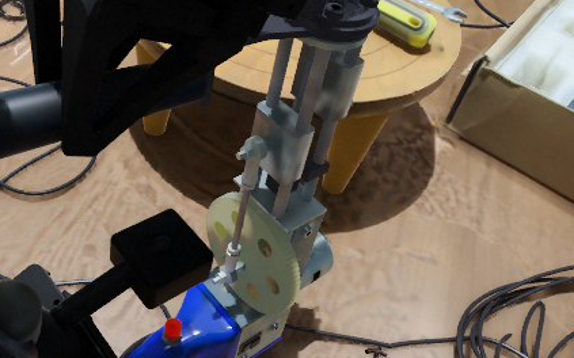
Between the surface at (x=292, y=152) and the surface at (x=148, y=354), the one more in the foreground is the surface at (x=292, y=152).
Weighing the surface at (x=107, y=31) against the surface at (x=449, y=341) for camera distance, the nearer is the surface at (x=107, y=31).
The picture puts the surface at (x=175, y=236) at a depth of 327 millimeters.
Comparing how far the surface at (x=268, y=330) and the surface at (x=73, y=86) are from the camera, the farther is the surface at (x=268, y=330).
The estimated distance from the surface at (x=268, y=330) to the surface at (x=175, y=236) is 152 millimeters.
